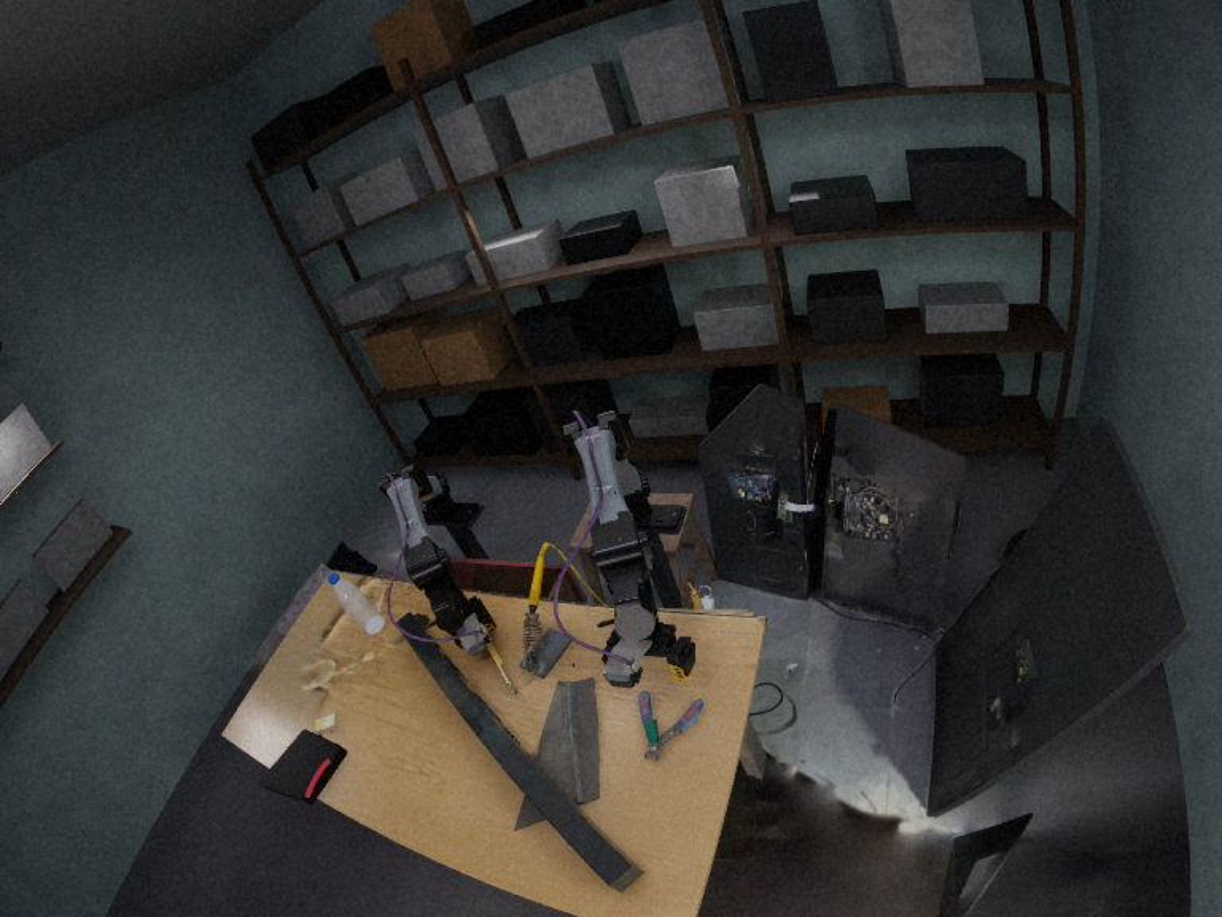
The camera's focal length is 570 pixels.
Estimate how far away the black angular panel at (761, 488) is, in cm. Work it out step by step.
Real span ~ 42.0 cm
Opposite edges: (703, 483), (825, 494)
Apparent span = sqrt((825 - 703)**2 + (494 - 483)**2) = 122 px
Depth = focal length * real span / apparent span = 570 * 42.0 / 122 = 196.2 cm
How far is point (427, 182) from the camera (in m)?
2.210
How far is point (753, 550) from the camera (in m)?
1.982
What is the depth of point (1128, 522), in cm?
79.6
